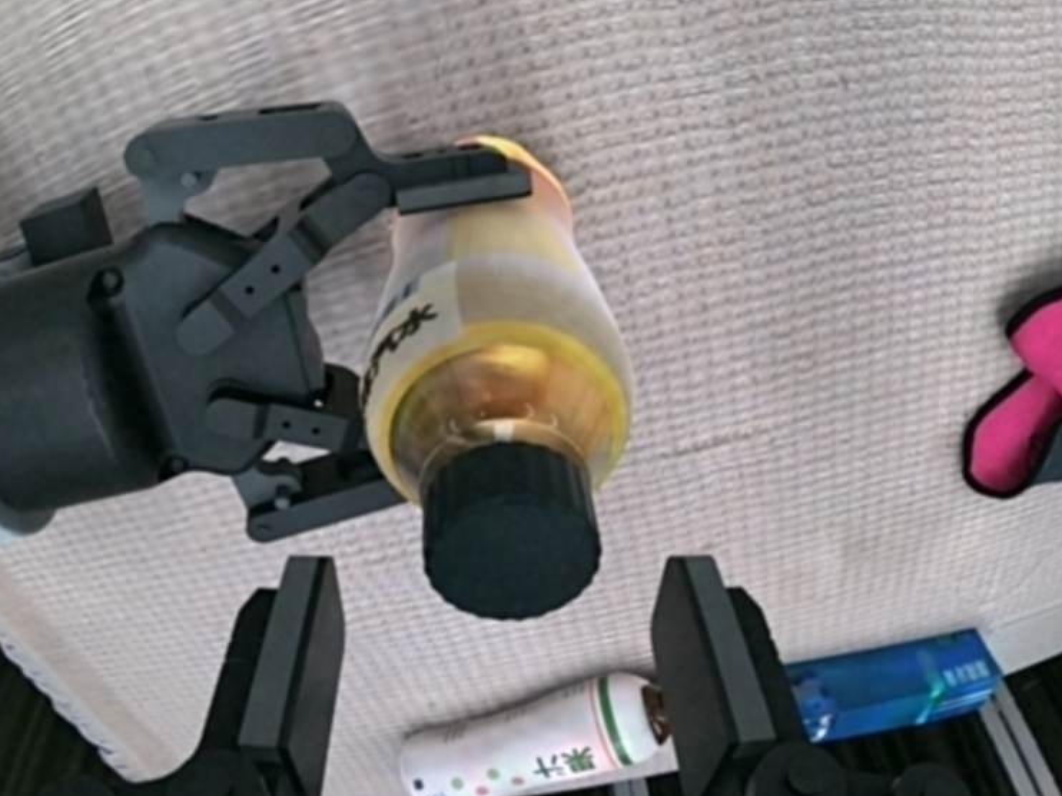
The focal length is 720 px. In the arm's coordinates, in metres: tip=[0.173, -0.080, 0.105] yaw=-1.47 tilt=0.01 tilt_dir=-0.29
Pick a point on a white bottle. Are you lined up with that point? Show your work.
White bottle: pixel (576, 715)
Spot straight below the gripper: (499, 575)
Error right in the image ≈ 0.067 m
Error up in the image ≈ -0.305 m
Image right, in the arm's axes = (cos(yaw), sin(yaw)) = (cos(-1.47), sin(-1.47)) = (0.101, -0.995)
Image up, in the arm's axes = (-sin(yaw), cos(yaw)) = (0.995, 0.101)
Move = error right × image right + error up × image up = 0.067 × (0.101, -0.995) + (-0.305) × (0.995, 0.101) = (-0.297, -0.097) m
Target = tip + move = (0.173, -0.080) + (-0.297, -0.097) = (-0.124, -0.177) m
Distance to move = √((-0.297)² + (-0.097)²) = 0.312 m
Lined up (within 0.02 m)? 0.312 ≥ 0.02, so no
